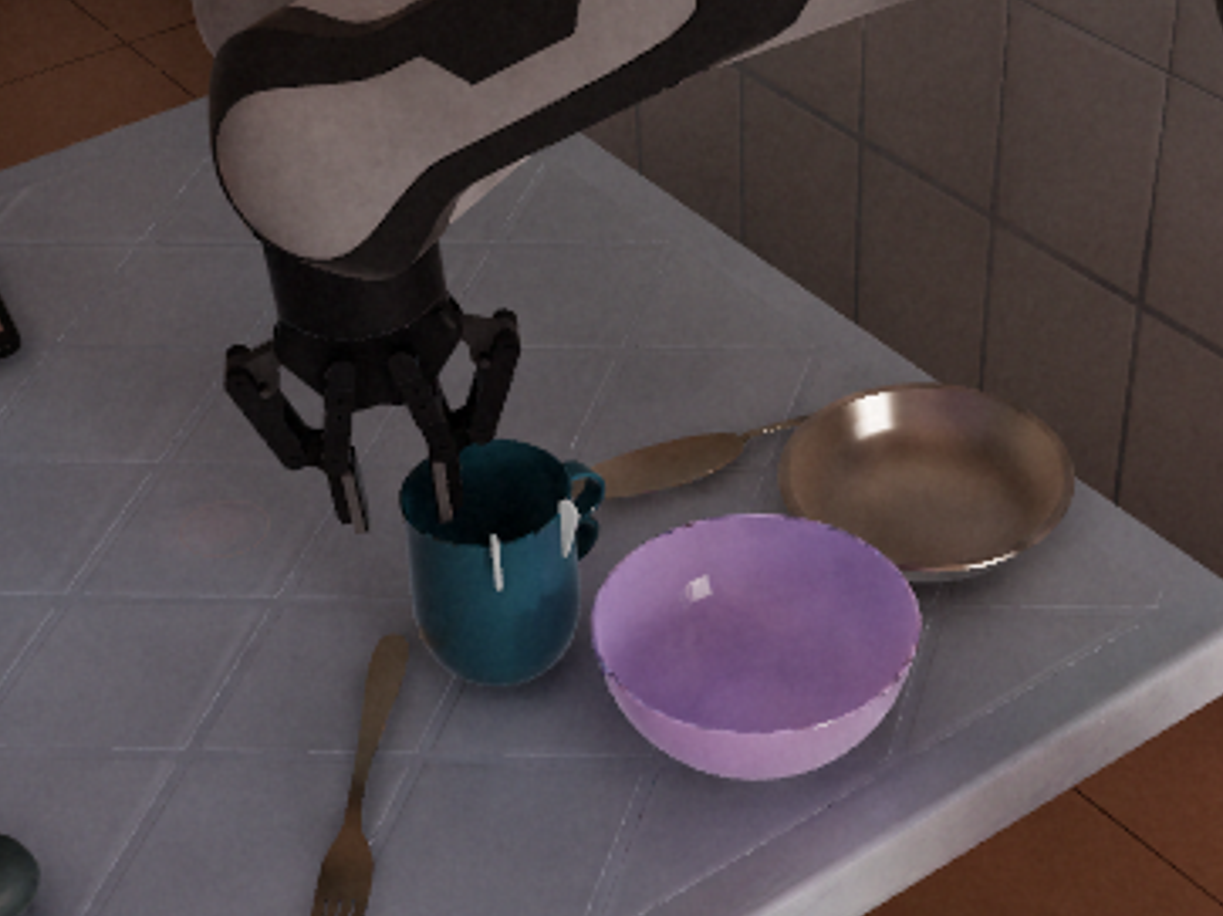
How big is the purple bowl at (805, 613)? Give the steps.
True size: about 15.1 cm
Edge pixels: (595, 647), (918, 647)
Size in pixels = 918 - 595 = 323 px
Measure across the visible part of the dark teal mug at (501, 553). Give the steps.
True size: about 11.9 cm
Edge pixels: (501, 439), (501, 686)
Size in pixels = 686 - 439 = 247 px
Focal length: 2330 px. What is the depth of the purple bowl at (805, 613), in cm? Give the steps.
Distance = focal length * true size / size in pixels = 2330 * 15.1 / 323 = 108.9 cm
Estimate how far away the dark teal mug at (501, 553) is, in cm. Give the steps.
Distance = focal length * true size / size in pixels = 2330 * 11.9 / 247 = 112.3 cm
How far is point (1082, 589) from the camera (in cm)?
118.0
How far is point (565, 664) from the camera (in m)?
1.151
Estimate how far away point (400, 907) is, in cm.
103.6
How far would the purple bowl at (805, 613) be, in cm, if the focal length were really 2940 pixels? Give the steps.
Distance = focal length * true size / size in pixels = 2940 * 15.1 / 323 = 137.4 cm
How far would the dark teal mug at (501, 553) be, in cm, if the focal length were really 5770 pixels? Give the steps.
Distance = focal length * true size / size in pixels = 5770 * 11.9 / 247 = 278.0 cm
